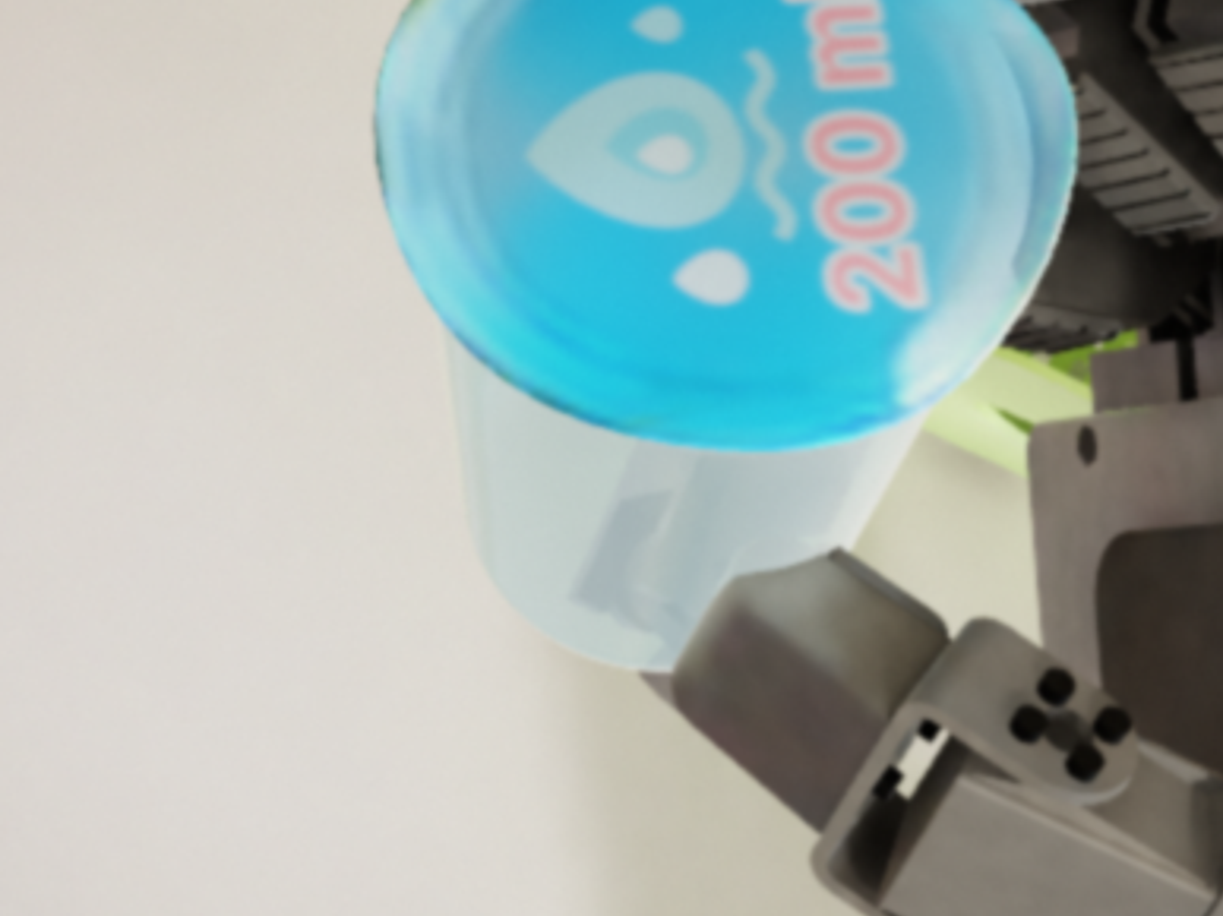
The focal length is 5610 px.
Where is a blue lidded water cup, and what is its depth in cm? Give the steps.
Position in the image: (620, 172)
Endpoints: (392, 36), (925, 419)
Apparent span = √((925 - 392)² + (419 - 36)²) = 656 px
Physical span ≈ 6.8 cm
Distance from the camera = focal length × physical span / apparent span = 5610 × 6.8 / 656 = 58.2 cm
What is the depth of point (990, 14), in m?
0.58
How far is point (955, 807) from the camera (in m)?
0.59
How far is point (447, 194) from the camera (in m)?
0.56
